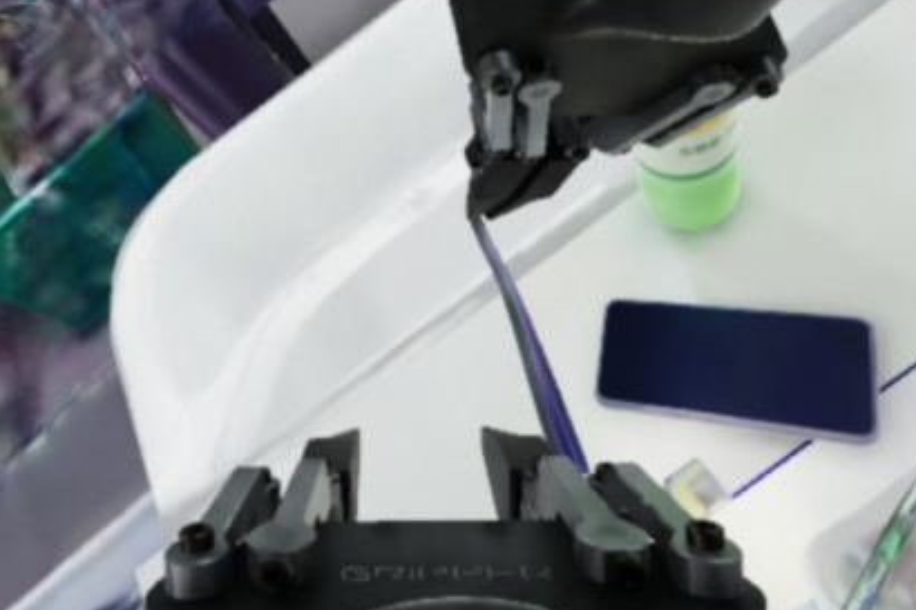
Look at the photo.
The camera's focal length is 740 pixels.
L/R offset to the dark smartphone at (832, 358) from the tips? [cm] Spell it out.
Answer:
Right by twenty-seven centimetres.
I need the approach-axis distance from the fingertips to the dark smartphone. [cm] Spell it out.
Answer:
Twenty-five centimetres.
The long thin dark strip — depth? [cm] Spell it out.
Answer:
Twenty-five centimetres.
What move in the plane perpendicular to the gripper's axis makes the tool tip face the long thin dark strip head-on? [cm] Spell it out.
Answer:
Right by four centimetres, up by zero centimetres.
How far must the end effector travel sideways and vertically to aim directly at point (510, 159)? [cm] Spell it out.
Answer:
Right by three centimetres, up by eight centimetres.
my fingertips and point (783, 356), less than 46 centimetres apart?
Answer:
Yes.
